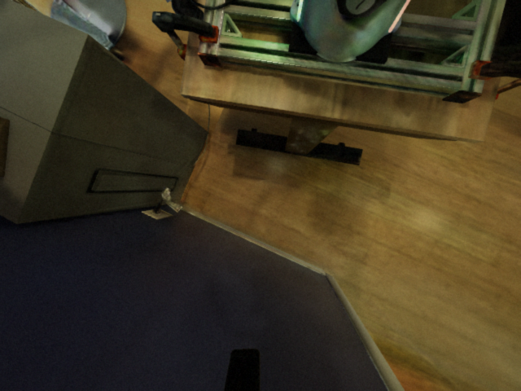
Question: Give the lateral move that would center the gripper on the spot at pixel (388, 7). [metres] Number only. Count right as positive.
Answer: +0.182

Question: In this picture, the spot at pixel (363, 25) is left of the gripper or right?
Answer: right

Question: Looking at the image, how far left or right of the fingertips is the spot at pixel (355, 14)? [metres] Number only. Use signs: + is right.
Answer: +0.133

Question: how far in front of the tool tip is the spot at pixel (388, 7), along the approach
[metres] Number only.
Answer: 0.222

Question: How far in front of the end effector tip, along its axis, is the spot at pixel (363, 25)? [metres] Number only.
Answer: 0.236

